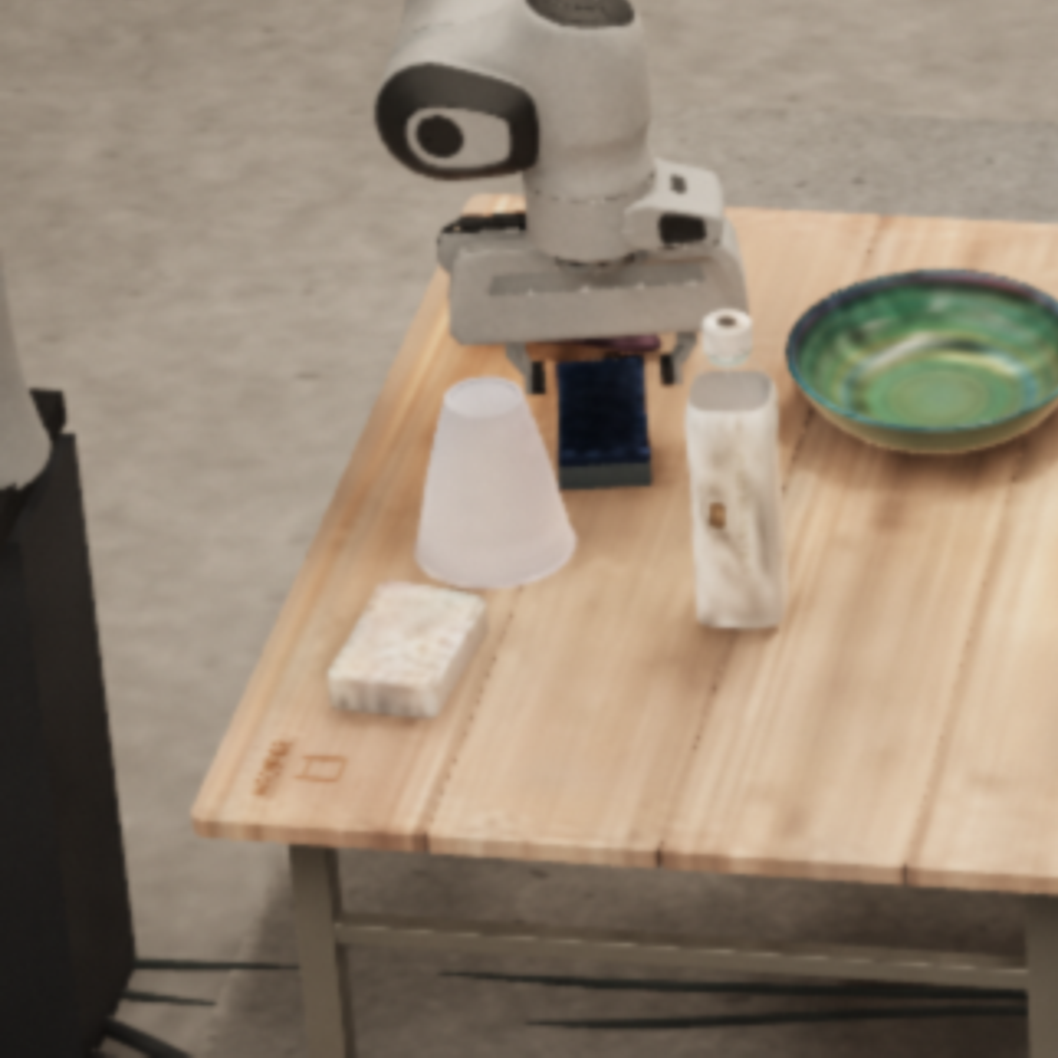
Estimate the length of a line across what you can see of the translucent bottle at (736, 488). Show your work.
True size ≈ 5.9 cm
Edges: (690, 491), (781, 486)
Size in pixels = √((781 − 690)² + (491 − 486)²) = 91 px
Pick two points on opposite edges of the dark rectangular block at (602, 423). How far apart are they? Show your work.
True size ≈ 5.9 cm
Edges: (559, 425), (646, 422)
Size in pixels = √((646 − 559)² + (425 − 422)²) = 87 px
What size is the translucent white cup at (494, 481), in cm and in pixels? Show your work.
True size ≈ 13.7 cm
Edges: (494, 378), (494, 588)
Size in pixels = 588 − 378 = 210 px
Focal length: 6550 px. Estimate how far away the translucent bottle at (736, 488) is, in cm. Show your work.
Distance from the camera = focal length × true size ÷ size in pixels = 6550 × 5.9 ÷ 91 = 424.7 cm
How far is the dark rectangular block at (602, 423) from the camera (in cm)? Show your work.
Distance from the camera = focal length × true size ÷ size in pixels = 6550 × 5.9 ÷ 87 = 444.2 cm
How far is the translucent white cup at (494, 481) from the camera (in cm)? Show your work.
Distance from the camera = focal length × true size ÷ size in pixels = 6550 × 13.7 ÷ 210 = 427.3 cm
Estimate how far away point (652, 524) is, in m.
4.351
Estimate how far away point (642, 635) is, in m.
4.233
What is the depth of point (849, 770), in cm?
409.3
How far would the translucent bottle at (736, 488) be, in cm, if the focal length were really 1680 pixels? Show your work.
Distance from the camera = focal length × true size ÷ size in pixels = 1680 × 5.9 ÷ 91 = 108.9 cm
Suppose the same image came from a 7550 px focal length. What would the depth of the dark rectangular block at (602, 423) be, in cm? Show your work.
Distance from the camera = focal length × true size ÷ size in pixels = 7550 × 5.9 ÷ 87 = 512.0 cm
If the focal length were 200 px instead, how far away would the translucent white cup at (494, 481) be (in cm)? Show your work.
Distance from the camera = focal length × true size ÷ size in pixels = 200 × 13.7 ÷ 210 = 13.0 cm
